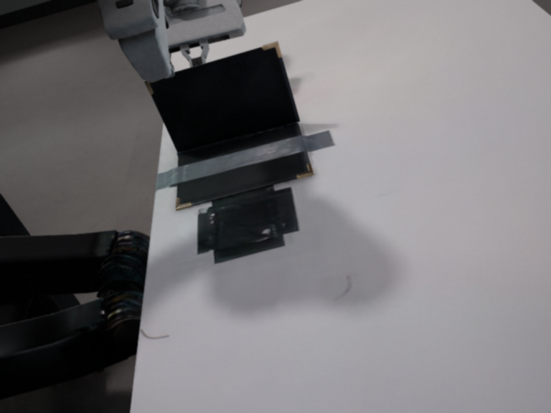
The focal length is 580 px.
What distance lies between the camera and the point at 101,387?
1.67 m

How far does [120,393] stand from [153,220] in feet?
2.90

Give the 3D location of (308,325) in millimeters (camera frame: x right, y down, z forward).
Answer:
(39, 144, 705)

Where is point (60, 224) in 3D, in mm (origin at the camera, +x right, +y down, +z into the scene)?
(-862, 71, 2339)

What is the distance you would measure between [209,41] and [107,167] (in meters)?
1.62

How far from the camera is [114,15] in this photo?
70.0 cm

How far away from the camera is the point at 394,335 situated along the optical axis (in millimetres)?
664

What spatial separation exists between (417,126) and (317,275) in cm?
34.1

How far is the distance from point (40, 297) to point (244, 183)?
81.8cm

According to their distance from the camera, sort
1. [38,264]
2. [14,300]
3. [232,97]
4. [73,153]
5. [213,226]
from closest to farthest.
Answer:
[213,226] → [232,97] → [38,264] → [14,300] → [73,153]

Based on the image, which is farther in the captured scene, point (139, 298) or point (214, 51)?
point (214, 51)

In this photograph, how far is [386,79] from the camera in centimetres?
108.9

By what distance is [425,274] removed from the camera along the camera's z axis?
0.72m

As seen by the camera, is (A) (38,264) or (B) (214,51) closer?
(A) (38,264)

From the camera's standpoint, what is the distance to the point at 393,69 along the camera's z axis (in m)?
1.11

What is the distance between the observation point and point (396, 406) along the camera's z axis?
1.963ft

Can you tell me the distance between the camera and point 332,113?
104.7cm

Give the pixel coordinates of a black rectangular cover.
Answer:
(192, 193)
